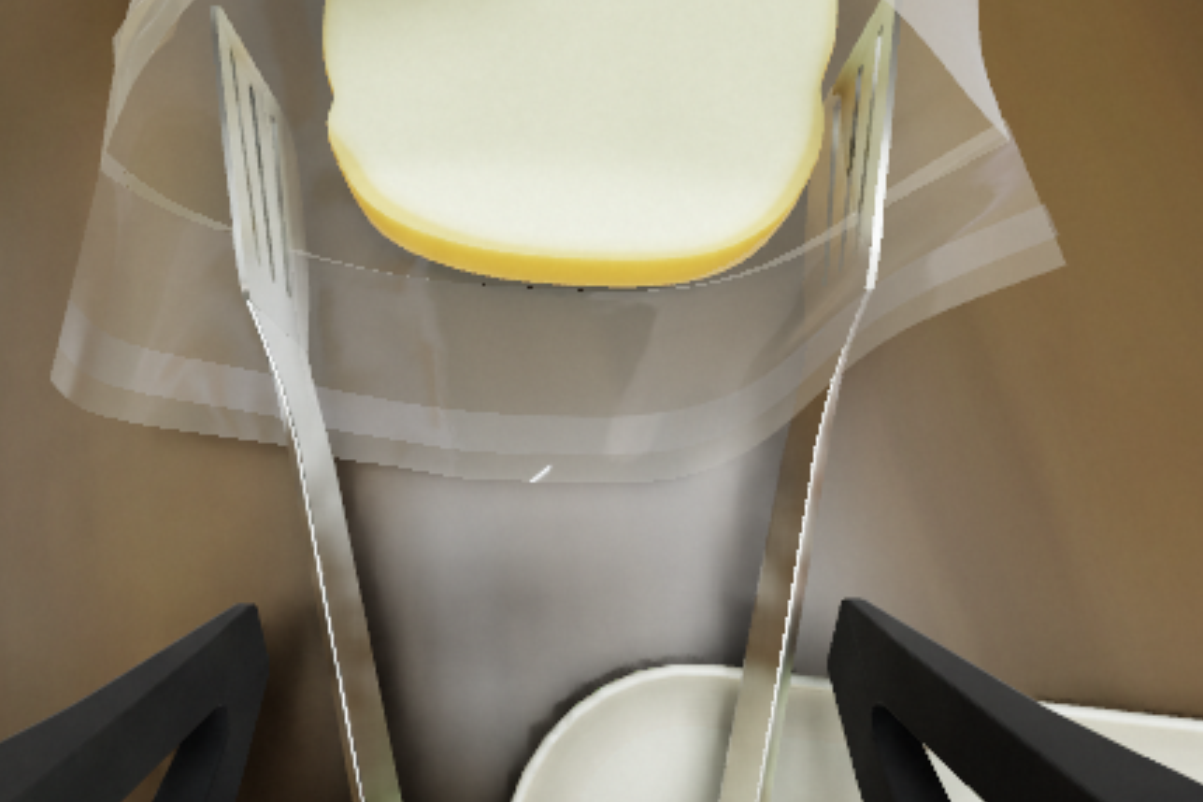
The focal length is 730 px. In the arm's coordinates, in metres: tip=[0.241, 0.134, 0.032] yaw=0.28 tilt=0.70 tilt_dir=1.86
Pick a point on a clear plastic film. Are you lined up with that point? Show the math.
Clear plastic film: pixel (607, 441)
Where the gripper would land if it went straight down: (544, 623)
Gap right in the picture ~ 0.012 m
Gap up in the picture ~ 0.034 m
Picture right, in the arm's axes = (cos(yaw), sin(yaw)) = (cos(0.28), sin(0.28)) = (0.961, 0.276)
Picture up, in the arm's axes = (-sin(yaw), cos(yaw)) = (-0.276, 0.961)
Move = gap right * picture right + gap up * picture up = 0.012 * (0.961, 0.276) + 0.034 * (-0.276, 0.961) = (0.002, 0.036) m
Goal = tip + move = (0.241, 0.134) + (0.002, 0.036) = (0.243, 0.170) m
Length of the move = sqrt(0.002**2 + 0.036**2) = 0.036 m
Lined up (within 0.02 m)? 0.036 >= 0.02, so no
